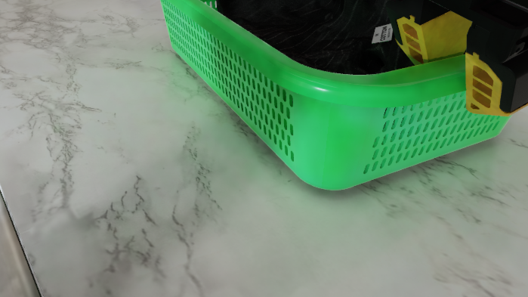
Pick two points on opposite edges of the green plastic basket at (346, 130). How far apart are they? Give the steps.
True size ≈ 30.6 cm
Opposite edges: (160, 1), (450, 152)
Apparent size = √((450 − 160)² + (152 − 1)²) = 327 px
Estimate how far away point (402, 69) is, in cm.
22.7
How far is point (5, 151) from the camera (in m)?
0.329
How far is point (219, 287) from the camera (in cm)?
22.3
